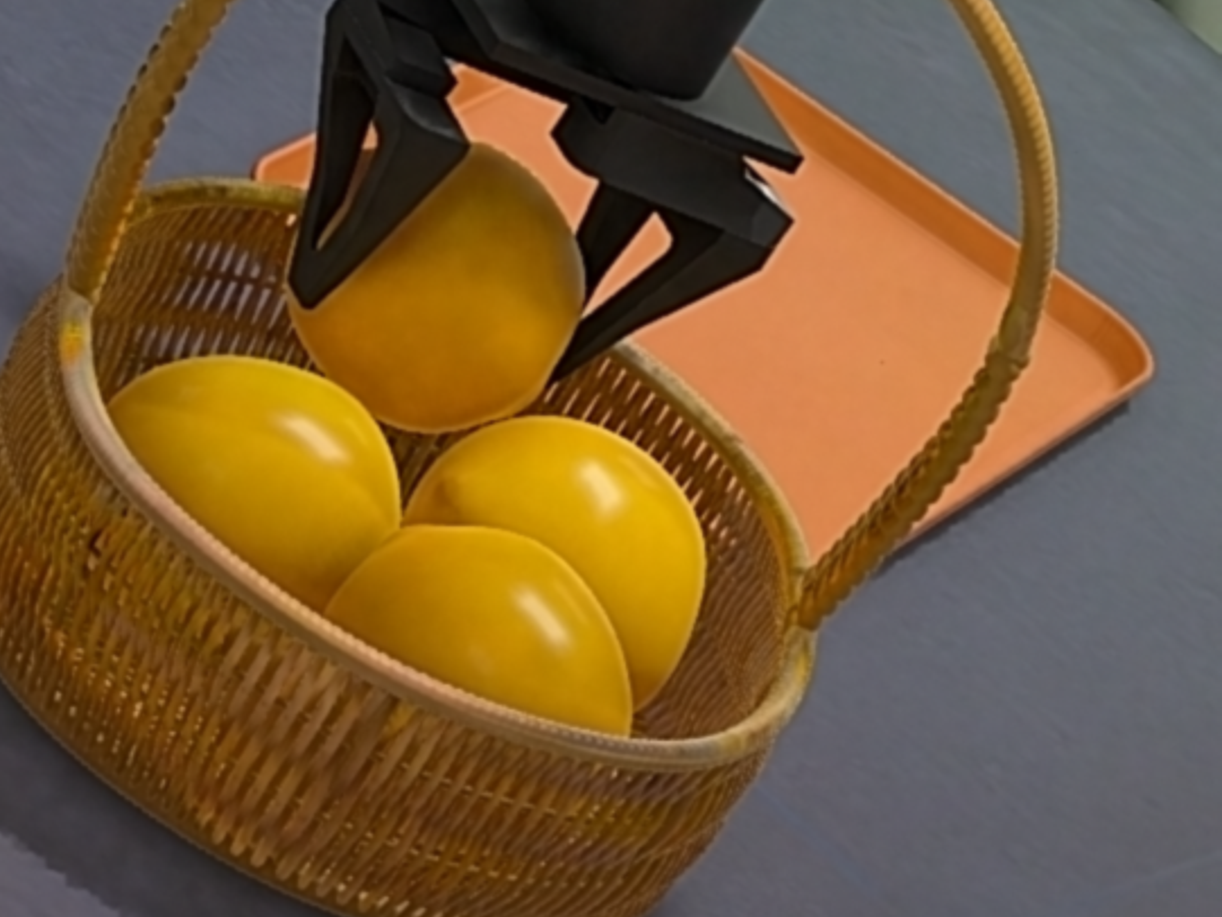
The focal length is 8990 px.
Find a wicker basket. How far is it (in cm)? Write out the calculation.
Pixel: (12, 498)
Edges: (128, 92), (859, 584)
Span in pixels = √((859 − 128)² + (584 − 92)²) = 881 px
Actual span ≈ 23.8 cm
Distance = focal length × actual span / span in pixels = 8990 × 23.8 / 881 = 242.9 cm
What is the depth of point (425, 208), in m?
2.396
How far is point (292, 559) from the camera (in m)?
2.350
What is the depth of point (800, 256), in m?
2.775
